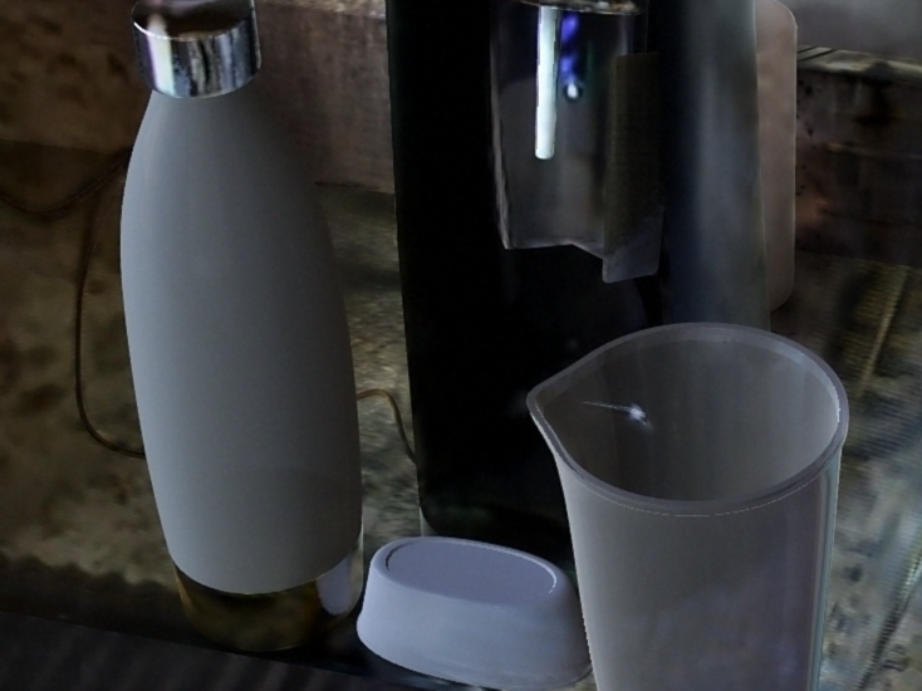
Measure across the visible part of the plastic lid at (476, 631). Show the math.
Actual size ≈ 5.5 cm
Opposite edges: (467, 683), (494, 545)
Size in pixels = √((494 − 467)² + (683 − 545)²) = 141 px
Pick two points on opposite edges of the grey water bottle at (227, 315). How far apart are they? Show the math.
Actual size ≈ 8.2 cm
Opposite edges: (127, 329), (344, 299)
Size in pixels = √((344 − 127)² + (329 − 299)²) = 219 px
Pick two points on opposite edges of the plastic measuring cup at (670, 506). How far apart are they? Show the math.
Actual size ≈ 9.1 cm
Opposite edges: (566, 506), (836, 506)
Size in pixels = 836 − 566 = 270 px
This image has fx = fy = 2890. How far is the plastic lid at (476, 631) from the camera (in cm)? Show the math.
Distance = focal length × actual size / size in pixels = 2890 × 5.5 / 141 = 112.7 cm
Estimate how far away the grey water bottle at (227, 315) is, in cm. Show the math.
Distance = focal length × actual size / size in pixels = 2890 × 8.2 / 219 = 108.2 cm
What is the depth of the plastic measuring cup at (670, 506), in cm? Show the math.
Distance = focal length × actual size / size in pixels = 2890 × 9.1 / 270 = 97.4 cm
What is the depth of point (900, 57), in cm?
132.8
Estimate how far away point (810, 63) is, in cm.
132.6
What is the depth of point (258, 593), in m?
1.14
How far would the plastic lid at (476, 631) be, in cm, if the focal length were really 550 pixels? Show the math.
Distance = focal length × actual size / size in pixels = 550 × 5.5 / 141 = 21.5 cm
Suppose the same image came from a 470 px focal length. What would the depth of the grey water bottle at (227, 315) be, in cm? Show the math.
Distance = focal length × actual size / size in pixels = 470 × 8.2 / 219 = 17.6 cm
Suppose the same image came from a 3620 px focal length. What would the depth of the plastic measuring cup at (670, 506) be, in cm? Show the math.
Distance = focal length × actual size / size in pixels = 3620 × 9.1 / 270 = 122.0 cm
